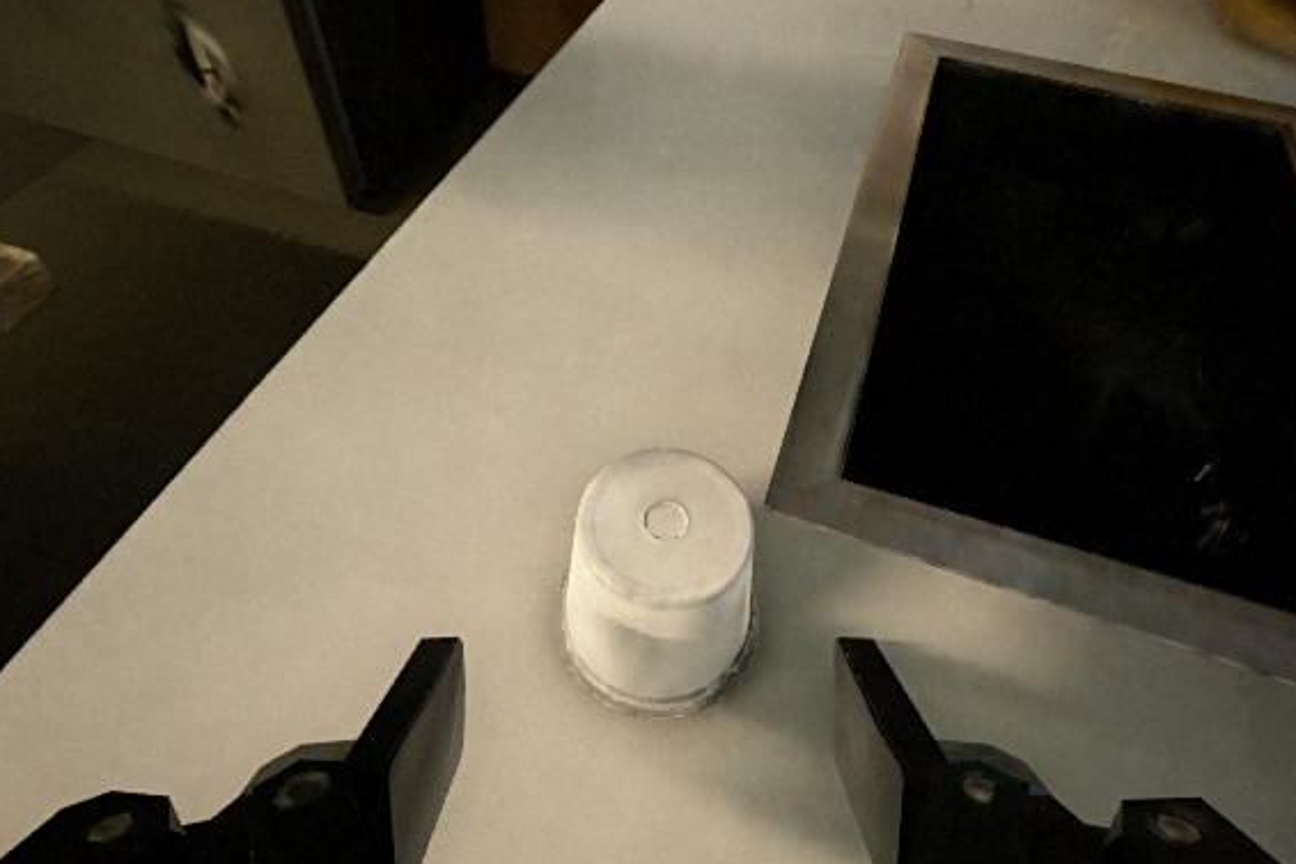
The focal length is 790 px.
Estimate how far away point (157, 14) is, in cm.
135.2
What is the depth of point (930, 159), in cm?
51.8
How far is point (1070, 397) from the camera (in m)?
0.56
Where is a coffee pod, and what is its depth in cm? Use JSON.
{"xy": [659, 560], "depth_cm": 15.5}
